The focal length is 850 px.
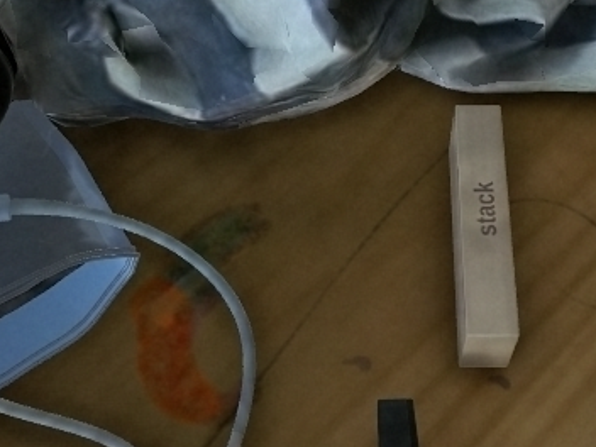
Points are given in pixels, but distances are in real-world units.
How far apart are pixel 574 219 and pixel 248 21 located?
11.6cm

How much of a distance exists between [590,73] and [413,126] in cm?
6.1

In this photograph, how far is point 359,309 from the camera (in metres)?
0.252

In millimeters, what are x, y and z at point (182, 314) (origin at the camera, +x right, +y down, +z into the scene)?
(-34, 27, 256)

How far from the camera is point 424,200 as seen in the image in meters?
0.269

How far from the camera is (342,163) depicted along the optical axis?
27.8 cm

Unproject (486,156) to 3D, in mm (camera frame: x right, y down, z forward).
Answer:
(55, -20, 246)

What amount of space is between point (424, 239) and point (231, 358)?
6.8 centimetres

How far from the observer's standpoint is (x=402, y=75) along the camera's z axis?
0.294m

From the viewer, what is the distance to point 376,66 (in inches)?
10.65

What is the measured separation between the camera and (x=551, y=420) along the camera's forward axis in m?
0.230

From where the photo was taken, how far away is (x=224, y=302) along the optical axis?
257 millimetres

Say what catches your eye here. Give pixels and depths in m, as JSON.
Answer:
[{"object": "wooden block", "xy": [488, 187], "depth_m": 0.241}]

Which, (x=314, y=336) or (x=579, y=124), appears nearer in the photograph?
(x=314, y=336)

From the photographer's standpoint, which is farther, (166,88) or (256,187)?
(256,187)

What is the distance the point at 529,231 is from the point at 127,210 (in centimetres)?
12.6

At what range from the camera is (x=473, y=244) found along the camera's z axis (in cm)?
23.2
